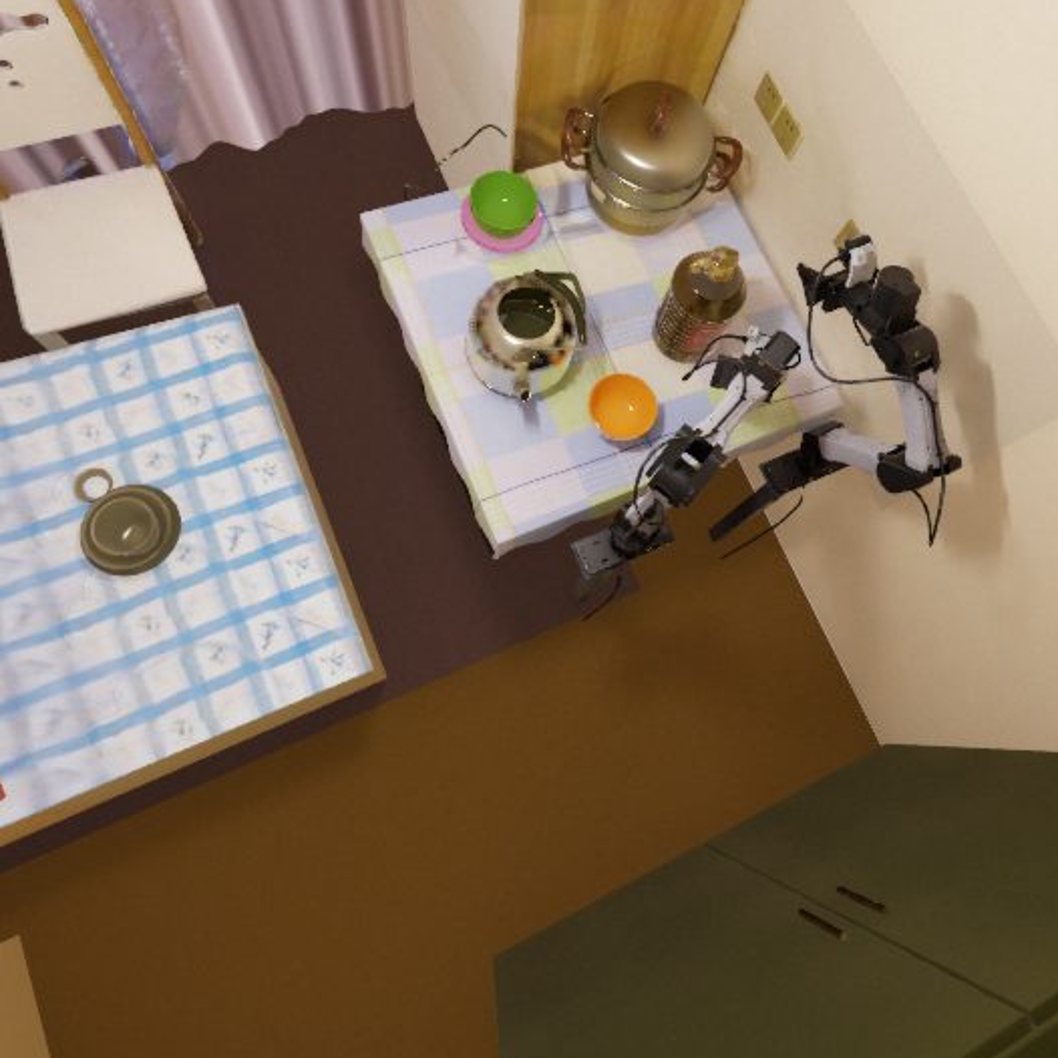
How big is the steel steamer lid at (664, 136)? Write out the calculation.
True size ≈ 25.6 cm
Edges: (593, 136), (714, 136)
Size in the image = 714 − 593 = 121 px
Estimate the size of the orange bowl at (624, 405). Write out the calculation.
True size ≈ 14.7 cm
Edges: (589, 406), (657, 406)
Size in the image = 657 − 589 = 68 px
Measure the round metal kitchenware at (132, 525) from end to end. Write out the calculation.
True size ≈ 13.6 cm
Edges: (91, 525), (158, 525)
Size in the image = 158 − 91 = 67 px
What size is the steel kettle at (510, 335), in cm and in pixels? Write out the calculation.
True size ≈ 24.4 cm
Edges: (466, 335), (586, 335)
Size in the image = 586 − 466 = 120 px
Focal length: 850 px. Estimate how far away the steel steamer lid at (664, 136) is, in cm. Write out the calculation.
Distance from the camera = focal length × true size / size in the image = 850 × 25.6 / 121 = 179.8 cm
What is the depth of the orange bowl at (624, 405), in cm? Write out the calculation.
Distance from the camera = focal length × true size / size in the image = 850 × 14.7 / 68 = 183.8 cm
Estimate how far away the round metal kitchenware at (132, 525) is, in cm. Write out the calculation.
Distance from the camera = focal length × true size / size in the image = 850 × 13.6 / 67 = 172.5 cm
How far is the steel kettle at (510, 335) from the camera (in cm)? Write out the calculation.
Distance from the camera = focal length × true size / size in the image = 850 × 24.4 / 120 = 172.8 cm
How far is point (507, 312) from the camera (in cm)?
191.0
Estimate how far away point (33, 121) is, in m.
1.989
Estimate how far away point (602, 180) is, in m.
1.865
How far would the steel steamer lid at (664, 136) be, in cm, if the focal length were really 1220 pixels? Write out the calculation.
Distance from the camera = focal length × true size / size in the image = 1220 × 25.6 / 121 = 258.1 cm
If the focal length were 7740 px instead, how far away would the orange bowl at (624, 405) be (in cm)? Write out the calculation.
Distance from the camera = focal length × true size / size in the image = 7740 × 14.7 / 68 = 1673.2 cm
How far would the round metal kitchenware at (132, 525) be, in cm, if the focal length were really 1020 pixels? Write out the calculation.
Distance from the camera = focal length × true size / size in the image = 1020 × 13.6 / 67 = 207.0 cm
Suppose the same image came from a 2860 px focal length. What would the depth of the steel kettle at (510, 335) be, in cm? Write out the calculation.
Distance from the camera = focal length × true size / size in the image = 2860 × 24.4 / 120 = 581.5 cm
